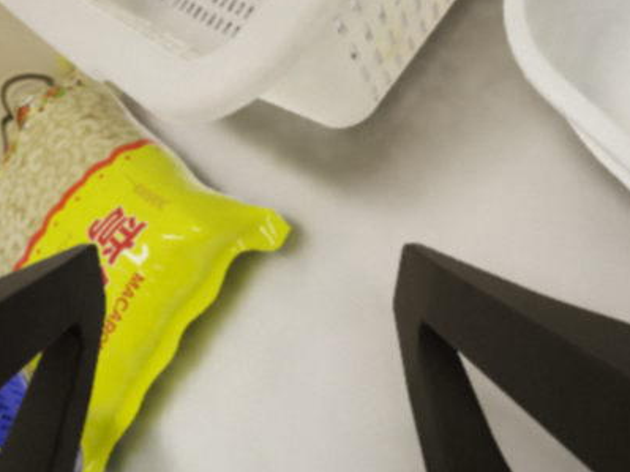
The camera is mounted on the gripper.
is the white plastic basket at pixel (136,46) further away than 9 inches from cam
no
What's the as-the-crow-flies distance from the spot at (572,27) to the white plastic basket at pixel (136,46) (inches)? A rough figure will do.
Best guess: 5 inches.
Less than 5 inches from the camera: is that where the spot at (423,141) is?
no
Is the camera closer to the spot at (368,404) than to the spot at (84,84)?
yes
